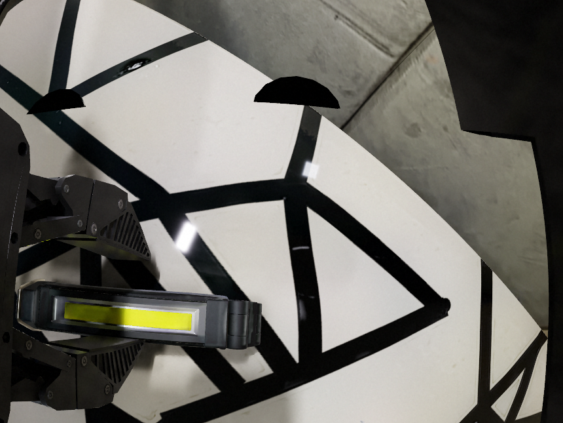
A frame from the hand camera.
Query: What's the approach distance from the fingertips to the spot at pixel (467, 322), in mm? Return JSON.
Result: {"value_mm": 87}
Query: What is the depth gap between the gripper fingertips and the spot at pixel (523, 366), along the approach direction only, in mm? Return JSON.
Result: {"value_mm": 106}
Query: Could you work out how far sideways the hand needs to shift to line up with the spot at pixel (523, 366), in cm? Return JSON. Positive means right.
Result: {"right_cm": 36.1}
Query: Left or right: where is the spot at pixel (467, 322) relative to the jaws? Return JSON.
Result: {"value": "right"}
